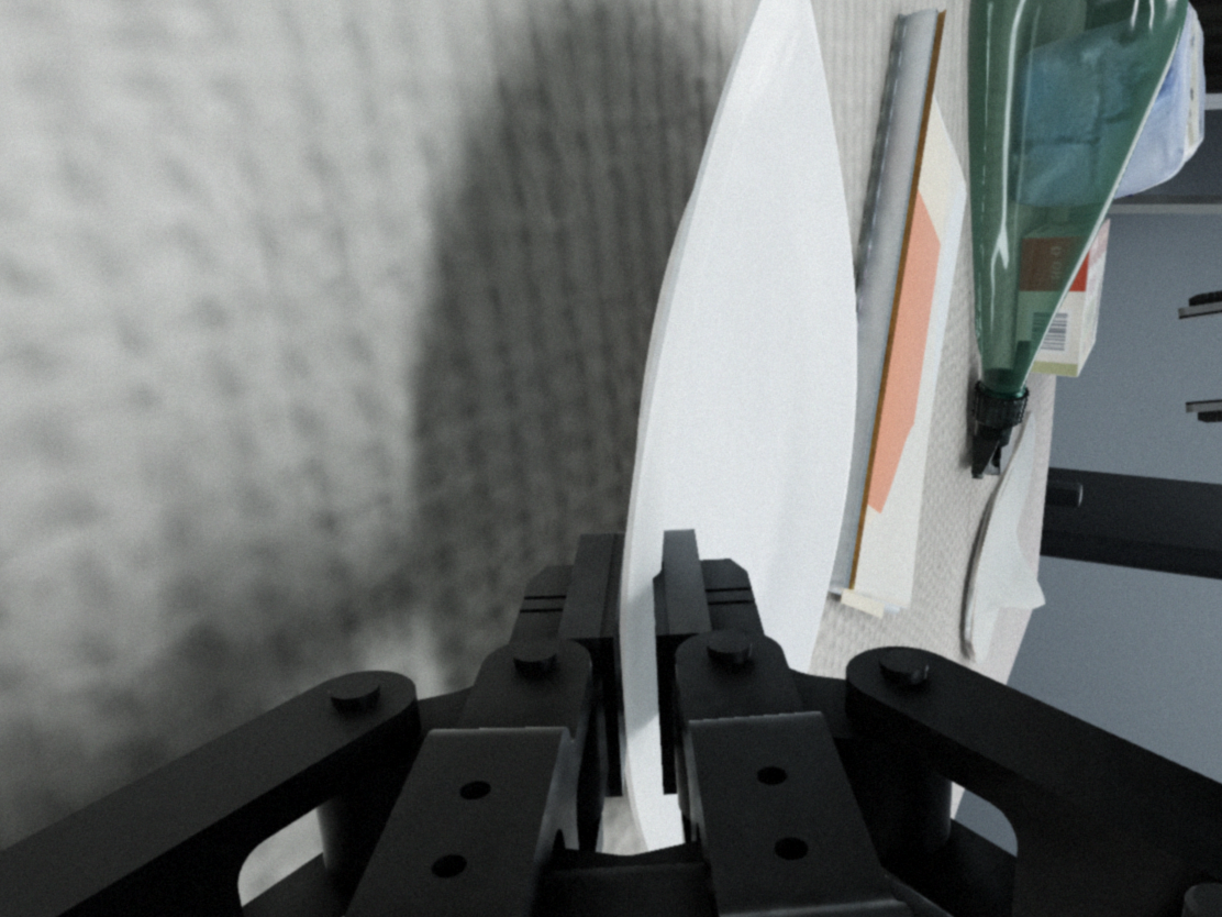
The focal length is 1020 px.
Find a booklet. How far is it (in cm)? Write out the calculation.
Pixel: (900, 151)
Edge pixels: (861, 595), (941, 12)
Size in the image = sqrt((941 - 861)^2 + (595 - 12)^2) = 588 px
Actual size ≈ 21.3 cm
Distance = focal length * actual size / size in the image = 1020 * 21.3 / 588 = 36.9 cm
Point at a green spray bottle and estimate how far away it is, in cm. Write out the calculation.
Pixel: (1042, 176)
Edge pixels: (967, 102), (1131, 156)
Size in the image = sqrt((1131 - 967)^2 + (156 - 102)^2) = 173 px
Actual size ≈ 8.2 cm
Distance = focal length * actual size / size in the image = 1020 * 8.2 / 173 = 48.3 cm
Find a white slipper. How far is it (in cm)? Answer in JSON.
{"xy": [1008, 585], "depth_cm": 72.5}
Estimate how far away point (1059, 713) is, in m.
0.100
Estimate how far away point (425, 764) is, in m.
0.086
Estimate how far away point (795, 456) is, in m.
0.272
